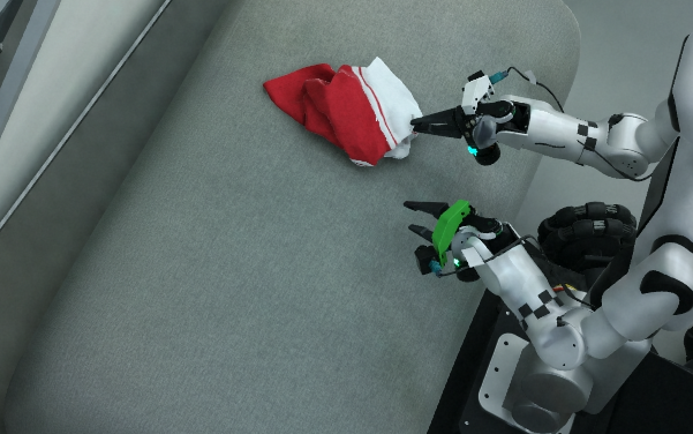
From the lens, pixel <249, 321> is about 11.1 feet away.
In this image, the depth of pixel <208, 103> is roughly 11.8 feet.
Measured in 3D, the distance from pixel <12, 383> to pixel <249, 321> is 1.2 feet.
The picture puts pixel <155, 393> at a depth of 10.9 feet.
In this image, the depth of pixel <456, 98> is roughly 12.2 feet.
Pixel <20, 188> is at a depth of 12.1 feet.
